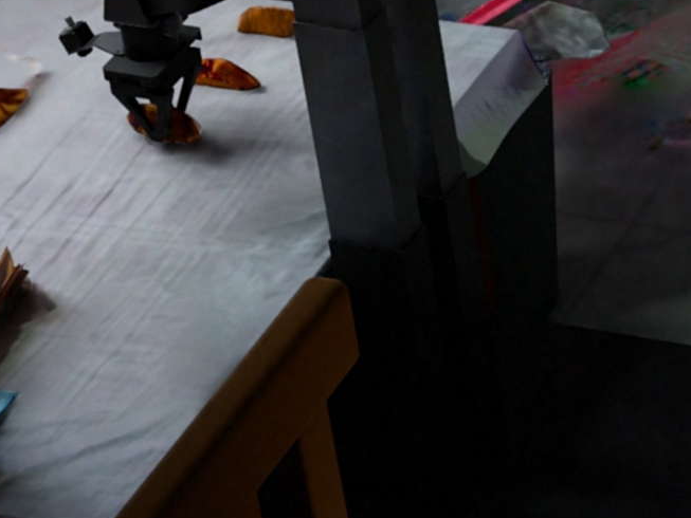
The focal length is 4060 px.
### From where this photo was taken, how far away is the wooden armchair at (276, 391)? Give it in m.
3.09m

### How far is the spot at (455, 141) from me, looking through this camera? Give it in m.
3.94m

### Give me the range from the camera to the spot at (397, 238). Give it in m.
3.86m

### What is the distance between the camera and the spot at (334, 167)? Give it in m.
3.85m

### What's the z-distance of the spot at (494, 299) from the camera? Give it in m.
4.48m

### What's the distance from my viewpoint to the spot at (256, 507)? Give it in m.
3.11m

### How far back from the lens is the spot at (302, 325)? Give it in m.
3.13m

